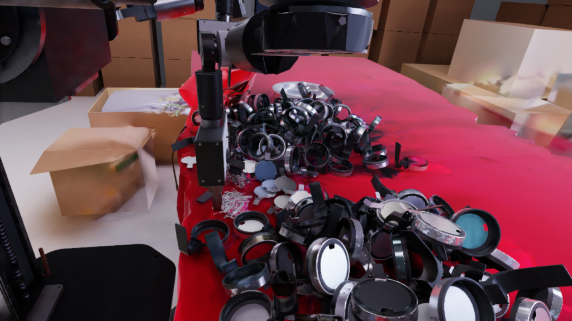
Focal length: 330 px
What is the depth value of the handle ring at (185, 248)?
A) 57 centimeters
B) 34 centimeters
A
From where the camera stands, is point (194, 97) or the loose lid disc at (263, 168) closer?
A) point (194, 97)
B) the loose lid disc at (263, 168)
B
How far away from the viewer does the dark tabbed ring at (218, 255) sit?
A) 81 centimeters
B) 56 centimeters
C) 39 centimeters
B
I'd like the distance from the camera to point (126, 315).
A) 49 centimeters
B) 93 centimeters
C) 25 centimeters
B
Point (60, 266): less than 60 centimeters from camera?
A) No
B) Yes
A
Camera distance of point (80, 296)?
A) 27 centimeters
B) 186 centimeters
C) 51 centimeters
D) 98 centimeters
D
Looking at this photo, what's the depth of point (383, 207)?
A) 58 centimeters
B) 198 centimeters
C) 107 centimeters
A
